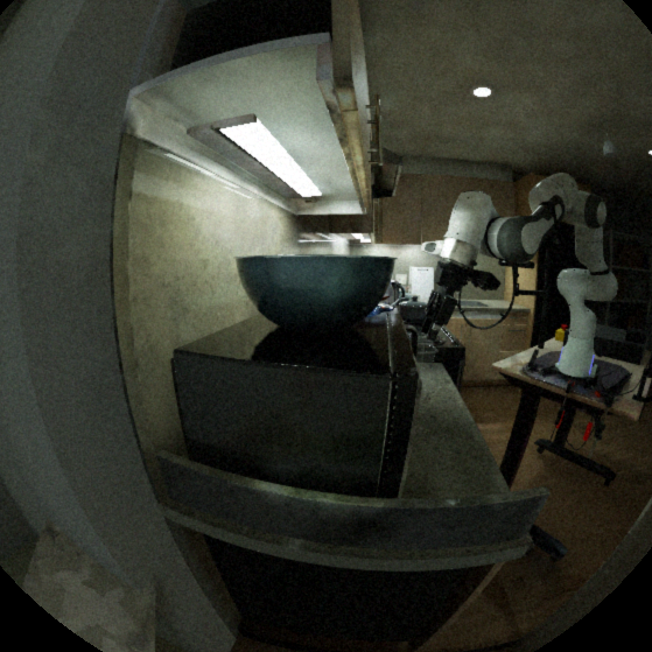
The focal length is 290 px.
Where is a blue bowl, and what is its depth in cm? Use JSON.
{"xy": [313, 278], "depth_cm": 39.1}
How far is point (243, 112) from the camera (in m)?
0.384
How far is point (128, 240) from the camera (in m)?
0.328
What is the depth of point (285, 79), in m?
0.301
